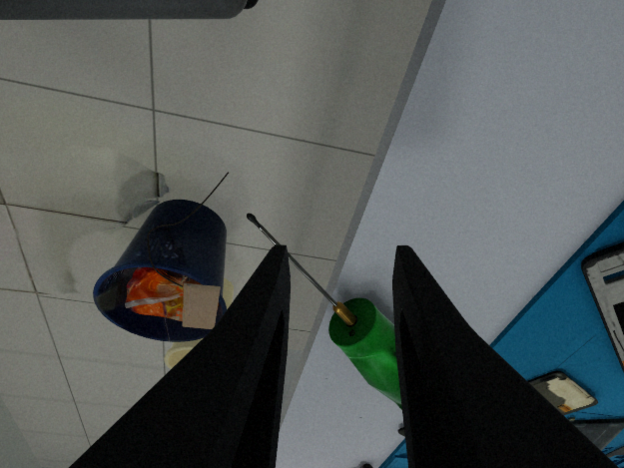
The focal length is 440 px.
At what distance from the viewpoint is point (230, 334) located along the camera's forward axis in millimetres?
72

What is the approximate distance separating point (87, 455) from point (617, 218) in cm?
23.9

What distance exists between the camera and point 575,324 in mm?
277

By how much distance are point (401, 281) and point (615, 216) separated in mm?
177

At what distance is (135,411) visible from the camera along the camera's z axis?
5.8 centimetres

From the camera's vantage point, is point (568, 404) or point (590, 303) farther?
point (568, 404)

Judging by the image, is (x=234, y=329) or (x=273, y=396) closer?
(x=234, y=329)

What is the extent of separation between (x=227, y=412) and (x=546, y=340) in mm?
292

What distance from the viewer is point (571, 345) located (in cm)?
29.4

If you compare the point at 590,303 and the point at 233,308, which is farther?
the point at 590,303

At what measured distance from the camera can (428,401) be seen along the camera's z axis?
0.091 meters

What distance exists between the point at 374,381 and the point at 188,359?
0.743 feet

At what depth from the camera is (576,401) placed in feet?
1.117

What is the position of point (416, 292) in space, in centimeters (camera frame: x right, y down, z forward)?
(2.0, 1.1, 8.2)

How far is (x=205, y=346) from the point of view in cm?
6.9

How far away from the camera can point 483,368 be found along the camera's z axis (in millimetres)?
62

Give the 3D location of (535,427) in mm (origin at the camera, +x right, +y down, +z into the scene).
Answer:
(27, 23, 53)

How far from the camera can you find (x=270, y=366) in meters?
0.096

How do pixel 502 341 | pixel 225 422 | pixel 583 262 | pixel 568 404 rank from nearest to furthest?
1. pixel 225 422
2. pixel 583 262
3. pixel 502 341
4. pixel 568 404

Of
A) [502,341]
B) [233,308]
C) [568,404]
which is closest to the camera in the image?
[233,308]

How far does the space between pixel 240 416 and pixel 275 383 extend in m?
0.031

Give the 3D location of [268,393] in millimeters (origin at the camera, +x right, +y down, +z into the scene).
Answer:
(-9, 33, 94)
